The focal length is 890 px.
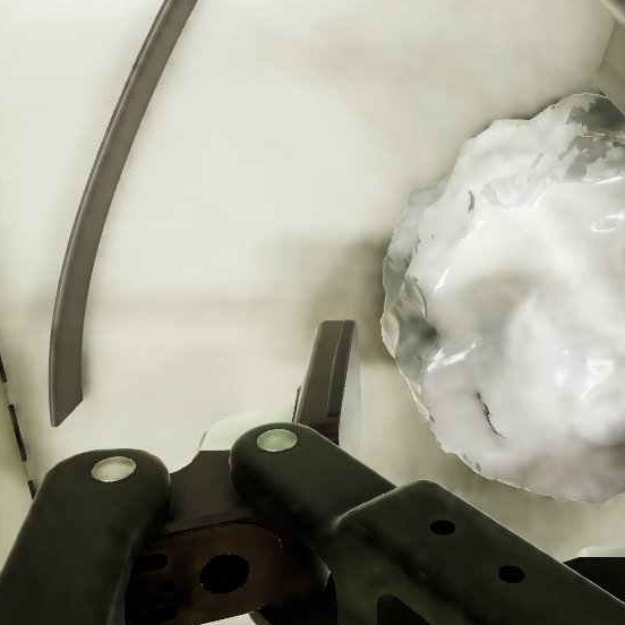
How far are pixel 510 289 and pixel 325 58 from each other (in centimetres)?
5.4

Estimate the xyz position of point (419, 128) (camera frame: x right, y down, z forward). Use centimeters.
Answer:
(2.0, -3.4, 16.9)

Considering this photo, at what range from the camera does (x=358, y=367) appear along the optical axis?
15.0 cm

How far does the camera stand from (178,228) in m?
0.182

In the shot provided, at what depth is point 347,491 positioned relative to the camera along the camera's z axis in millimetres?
97

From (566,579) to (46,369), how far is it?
147 mm

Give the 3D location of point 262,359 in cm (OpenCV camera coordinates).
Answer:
(-1.1, 1.0, 19.2)

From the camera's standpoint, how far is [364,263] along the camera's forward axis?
0.181 m

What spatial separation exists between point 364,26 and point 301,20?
0.011 metres

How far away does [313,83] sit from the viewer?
0.168 meters

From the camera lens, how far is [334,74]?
0.167 metres

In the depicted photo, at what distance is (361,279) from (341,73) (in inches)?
1.57

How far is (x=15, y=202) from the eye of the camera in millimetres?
183

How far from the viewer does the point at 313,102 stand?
16.9cm

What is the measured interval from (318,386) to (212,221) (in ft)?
0.213

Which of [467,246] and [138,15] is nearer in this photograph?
[467,246]

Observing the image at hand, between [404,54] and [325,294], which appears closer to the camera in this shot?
[404,54]

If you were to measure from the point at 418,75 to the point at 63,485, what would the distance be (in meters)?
0.100

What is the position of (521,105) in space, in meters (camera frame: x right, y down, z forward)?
(0.039, -0.038, 0.165)

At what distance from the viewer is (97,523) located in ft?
0.312

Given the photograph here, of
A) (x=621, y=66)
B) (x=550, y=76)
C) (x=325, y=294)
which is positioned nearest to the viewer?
(x=621, y=66)

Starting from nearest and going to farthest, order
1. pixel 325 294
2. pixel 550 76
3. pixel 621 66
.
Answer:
1. pixel 621 66
2. pixel 550 76
3. pixel 325 294

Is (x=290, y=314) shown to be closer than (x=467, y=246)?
No
